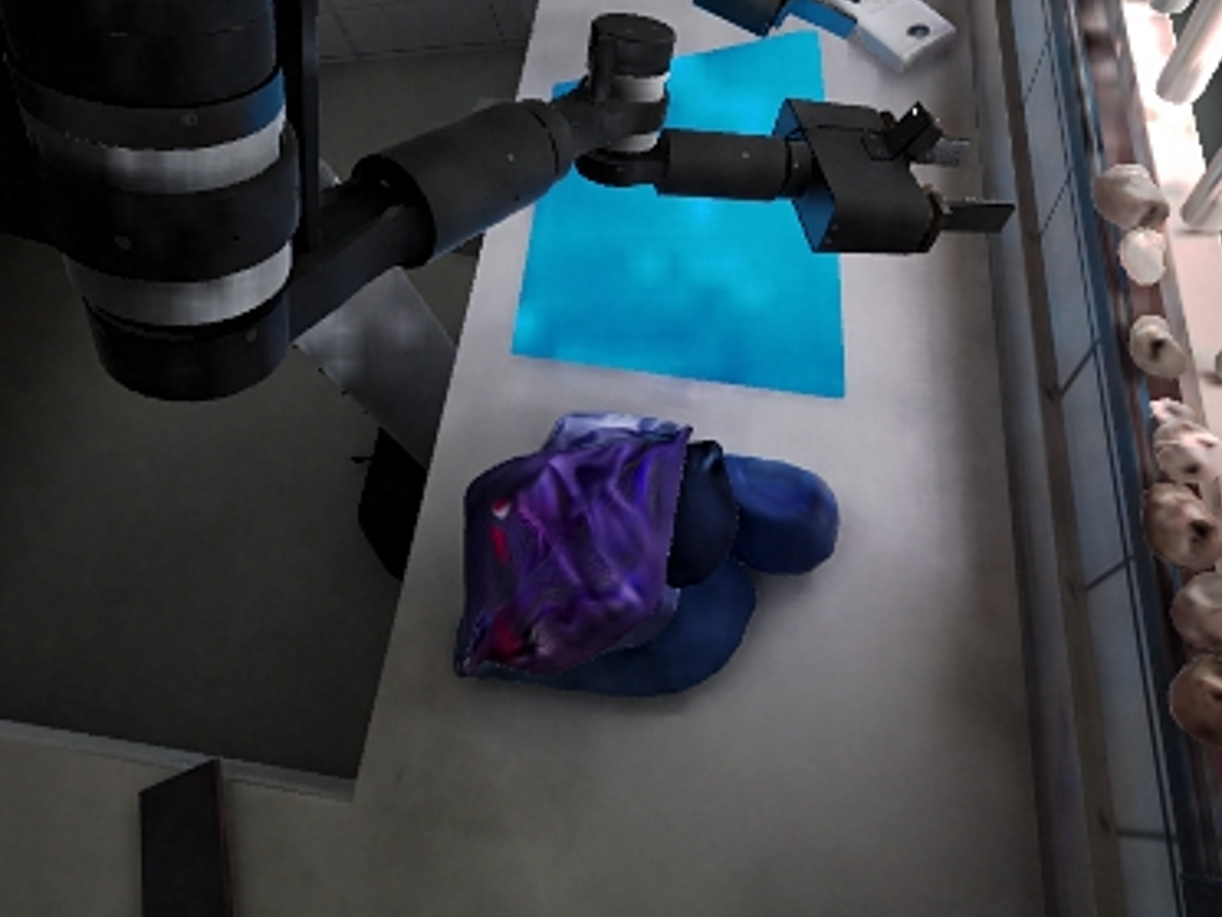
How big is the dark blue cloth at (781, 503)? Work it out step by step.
True size ≈ 9.2 cm
Endpoints: (781, 460), (781, 574)
Size in pixels = 574 - 460 = 114 px
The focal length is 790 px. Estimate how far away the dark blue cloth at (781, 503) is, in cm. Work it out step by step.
Distance = focal length · true size / size in pixels = 790 · 9.2 / 114 = 63.8 cm
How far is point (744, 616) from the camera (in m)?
0.636
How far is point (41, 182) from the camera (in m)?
0.244
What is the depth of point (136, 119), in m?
0.227
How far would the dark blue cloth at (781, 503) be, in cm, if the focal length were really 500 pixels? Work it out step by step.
Distance = focal length · true size / size in pixels = 500 · 9.2 / 114 = 40.4 cm
